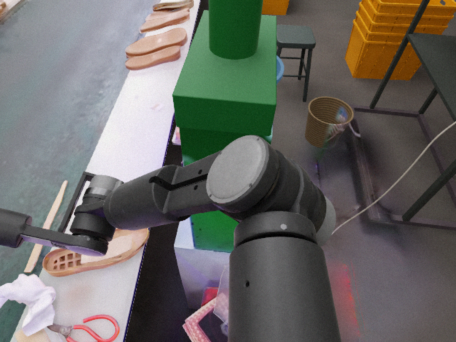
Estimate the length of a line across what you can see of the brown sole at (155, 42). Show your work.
Actual span: about 30.8 cm
Edges: (125, 50), (186, 35)
Span in pixels = sqrt((186 - 125)^2 + (50 - 35)^2) = 63 px
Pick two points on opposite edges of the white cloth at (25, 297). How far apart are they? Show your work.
Actual span: about 13.1 cm
Edges: (15, 280), (44, 326)
Span in pixels = sqrt((44 - 15)^2 + (326 - 280)^2) = 54 px
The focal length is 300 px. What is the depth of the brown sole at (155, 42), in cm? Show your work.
Depth = focal length * actual span / span in pixels = 300 * 30.8 / 63 = 146.7 cm
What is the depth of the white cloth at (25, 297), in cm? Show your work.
Depth = focal length * actual span / span in pixels = 300 * 13.1 / 54 = 72.8 cm
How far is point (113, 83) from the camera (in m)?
1.369
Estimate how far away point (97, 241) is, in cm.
53.6
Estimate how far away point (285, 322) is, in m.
0.238
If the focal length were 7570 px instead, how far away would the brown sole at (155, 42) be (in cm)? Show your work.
Depth = focal length * actual span / span in pixels = 7570 * 30.8 / 63 = 3700.9 cm
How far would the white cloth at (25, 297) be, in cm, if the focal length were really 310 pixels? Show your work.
Depth = focal length * actual span / span in pixels = 310 * 13.1 / 54 = 75.2 cm
